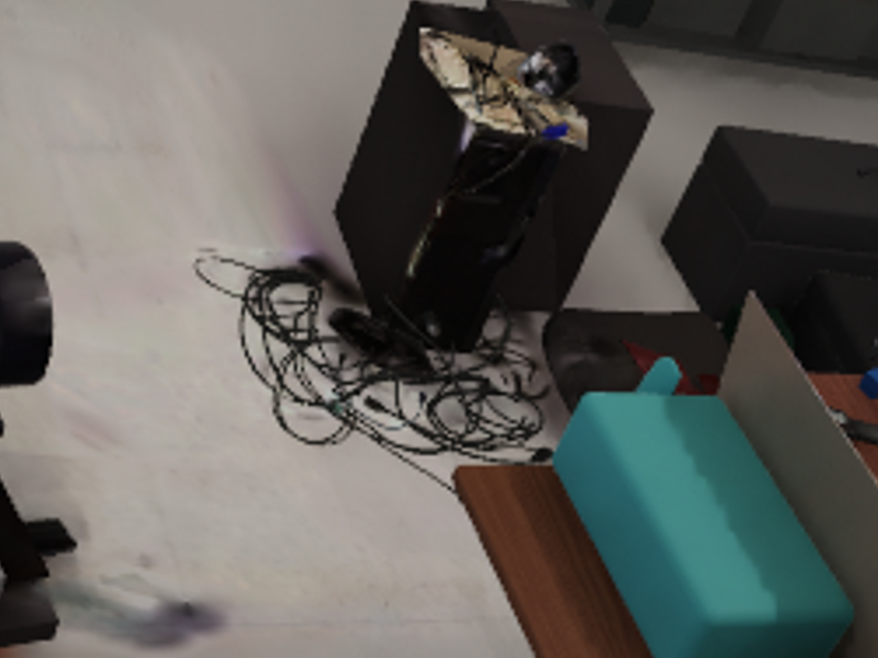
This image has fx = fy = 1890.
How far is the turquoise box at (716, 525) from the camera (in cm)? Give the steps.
Physical size: about 24.5 cm
Edges: (616, 580), (779, 491)
Size in the image = sqrt((779 - 616)^2 + (580 - 491)^2) = 186 px
Distance from the camera = focal length * physical size / size in the image = 1890 * 24.5 / 186 = 249.0 cm
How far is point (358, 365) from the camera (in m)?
3.61
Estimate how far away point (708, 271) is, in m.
4.09
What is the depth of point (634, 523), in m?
2.34
